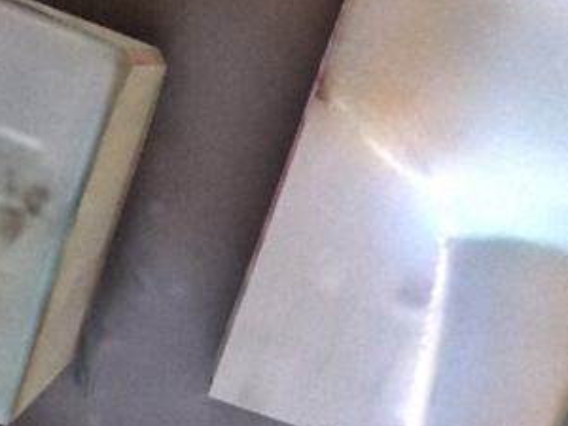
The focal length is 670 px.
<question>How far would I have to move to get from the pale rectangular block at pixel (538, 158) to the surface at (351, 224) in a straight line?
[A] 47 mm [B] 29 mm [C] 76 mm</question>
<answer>A</answer>
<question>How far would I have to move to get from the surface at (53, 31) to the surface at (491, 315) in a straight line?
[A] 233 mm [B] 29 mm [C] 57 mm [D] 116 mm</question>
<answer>D</answer>
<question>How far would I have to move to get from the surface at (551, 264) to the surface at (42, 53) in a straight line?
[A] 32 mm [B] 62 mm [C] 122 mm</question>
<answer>C</answer>
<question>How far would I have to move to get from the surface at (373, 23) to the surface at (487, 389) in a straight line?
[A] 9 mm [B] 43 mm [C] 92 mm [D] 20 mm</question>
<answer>C</answer>
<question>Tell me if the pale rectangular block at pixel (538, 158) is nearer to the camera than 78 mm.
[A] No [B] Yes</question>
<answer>A</answer>
